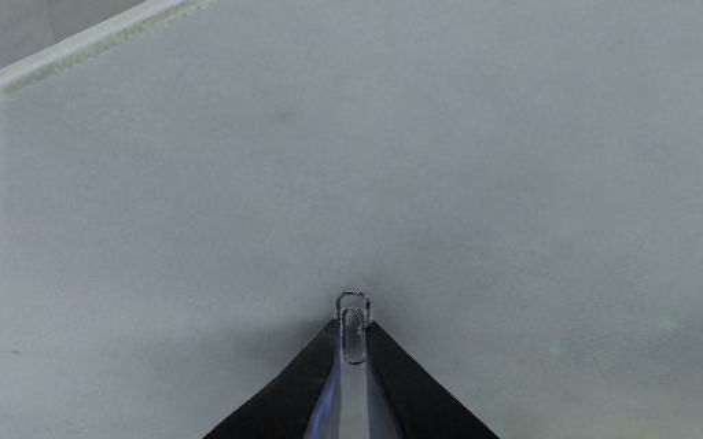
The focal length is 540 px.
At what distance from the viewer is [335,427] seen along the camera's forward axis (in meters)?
0.112

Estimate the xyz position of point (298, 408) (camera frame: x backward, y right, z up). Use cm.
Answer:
(-8.9, -0.9, -3.1)

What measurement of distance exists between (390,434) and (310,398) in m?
0.015

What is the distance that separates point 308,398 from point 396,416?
1.5 centimetres

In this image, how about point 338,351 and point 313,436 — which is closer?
point 313,436

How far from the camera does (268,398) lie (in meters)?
0.093

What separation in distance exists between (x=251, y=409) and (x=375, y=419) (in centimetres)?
2.9

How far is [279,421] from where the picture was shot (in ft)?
0.279

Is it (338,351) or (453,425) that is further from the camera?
(338,351)

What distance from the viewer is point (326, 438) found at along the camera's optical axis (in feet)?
0.328

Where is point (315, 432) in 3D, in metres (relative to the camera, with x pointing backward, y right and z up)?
(-0.088, -0.006, -0.035)

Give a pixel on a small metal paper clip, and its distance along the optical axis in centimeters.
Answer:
[342, 314], 12.8 centimeters

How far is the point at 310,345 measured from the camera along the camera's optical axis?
115 millimetres

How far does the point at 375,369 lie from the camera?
0.107m

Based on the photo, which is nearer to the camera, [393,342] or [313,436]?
[313,436]

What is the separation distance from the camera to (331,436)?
0.107 m

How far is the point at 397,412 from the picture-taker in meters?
0.090

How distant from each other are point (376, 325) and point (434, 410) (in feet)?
0.131
